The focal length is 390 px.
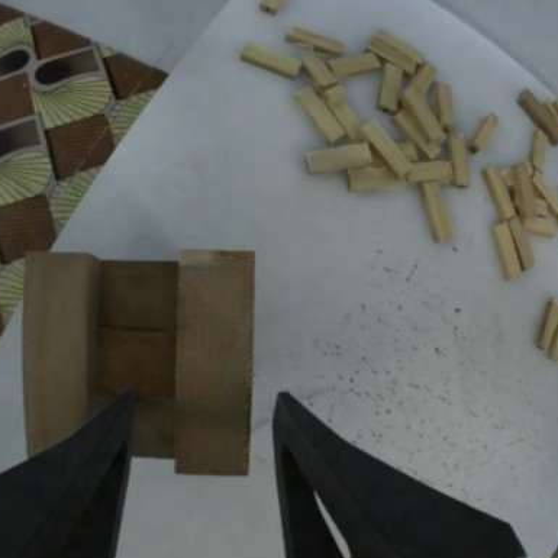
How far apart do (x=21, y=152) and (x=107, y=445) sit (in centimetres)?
92.2

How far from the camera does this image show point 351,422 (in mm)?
289

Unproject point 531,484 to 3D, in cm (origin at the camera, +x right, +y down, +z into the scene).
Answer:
(27.9, 22.8, 32.1)

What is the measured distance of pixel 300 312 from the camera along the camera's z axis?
28.7 cm

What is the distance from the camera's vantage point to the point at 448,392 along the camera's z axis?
30.6cm

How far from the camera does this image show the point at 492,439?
31.3 centimetres

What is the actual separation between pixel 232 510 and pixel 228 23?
1.356ft

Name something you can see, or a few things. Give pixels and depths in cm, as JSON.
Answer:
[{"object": "brown block", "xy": [205, 355], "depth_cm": 11.0}]

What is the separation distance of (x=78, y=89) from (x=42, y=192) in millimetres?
276

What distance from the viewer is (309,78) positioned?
11.67 inches

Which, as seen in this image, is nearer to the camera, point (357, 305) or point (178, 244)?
point (178, 244)

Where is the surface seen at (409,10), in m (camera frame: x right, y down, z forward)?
(0.155, -0.277, 0.331)

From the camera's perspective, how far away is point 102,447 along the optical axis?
0.070 meters

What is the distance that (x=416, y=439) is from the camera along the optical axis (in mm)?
298

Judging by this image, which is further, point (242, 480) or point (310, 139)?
point (310, 139)

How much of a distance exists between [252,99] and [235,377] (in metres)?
0.251

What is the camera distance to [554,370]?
33.2cm
